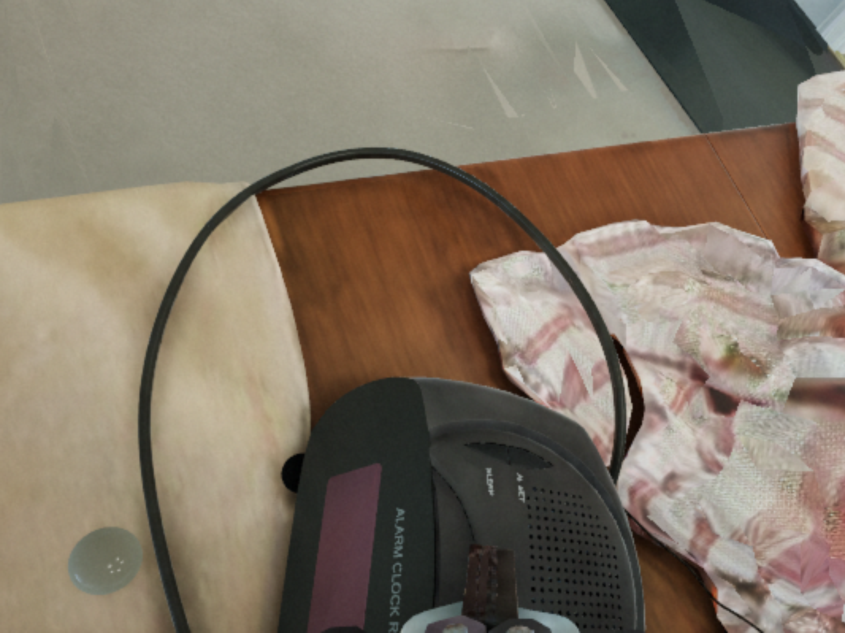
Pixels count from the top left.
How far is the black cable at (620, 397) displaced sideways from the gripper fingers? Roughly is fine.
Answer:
Around 0.05 m right.
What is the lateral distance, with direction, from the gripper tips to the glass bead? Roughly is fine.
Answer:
Best guess: 0.12 m left.
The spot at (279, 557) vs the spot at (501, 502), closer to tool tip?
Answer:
The spot at (501, 502), it's closer.
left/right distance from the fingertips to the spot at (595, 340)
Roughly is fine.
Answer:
About 0.04 m right, I think.
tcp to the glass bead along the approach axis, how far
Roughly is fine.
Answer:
0.03 m from the fingertips.
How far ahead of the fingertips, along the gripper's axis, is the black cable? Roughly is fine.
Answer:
The black cable is 0.09 m ahead.
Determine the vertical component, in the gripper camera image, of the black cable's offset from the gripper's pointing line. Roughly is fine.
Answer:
That's 0.03 m up, gripper frame.
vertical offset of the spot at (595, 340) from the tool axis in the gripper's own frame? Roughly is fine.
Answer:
Target offset 0.04 m up.
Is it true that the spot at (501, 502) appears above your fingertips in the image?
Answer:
Yes.
